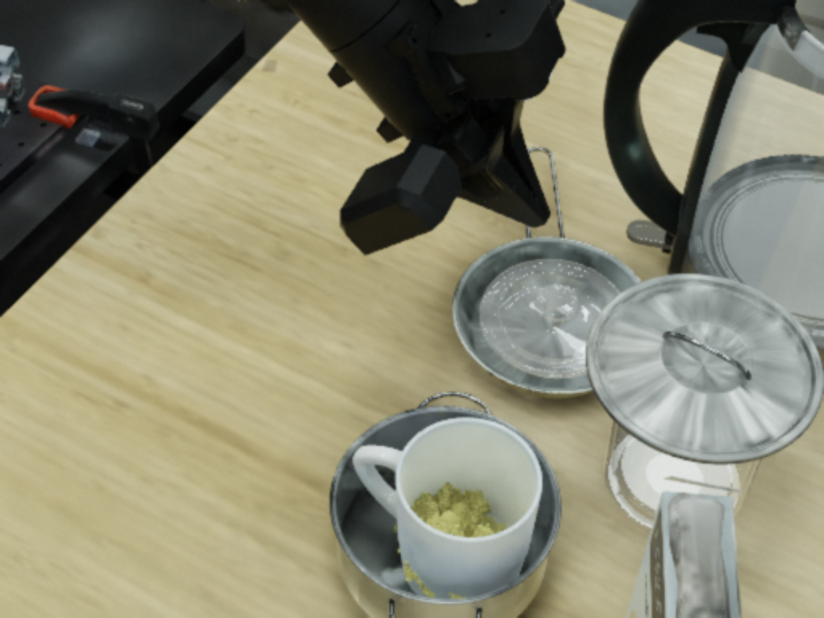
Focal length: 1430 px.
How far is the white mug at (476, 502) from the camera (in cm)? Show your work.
Real span ≈ 7.7 cm
Opposite edges: (397, 528), (542, 482)
Span in pixels = √((542 − 397)² + (528 − 482)²) = 152 px
Distance from the camera = focal length × real span ÷ span in pixels = 1430 × 7.7 ÷ 152 = 72.4 cm
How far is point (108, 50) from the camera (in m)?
1.151
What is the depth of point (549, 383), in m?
0.854
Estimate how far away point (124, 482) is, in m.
0.805
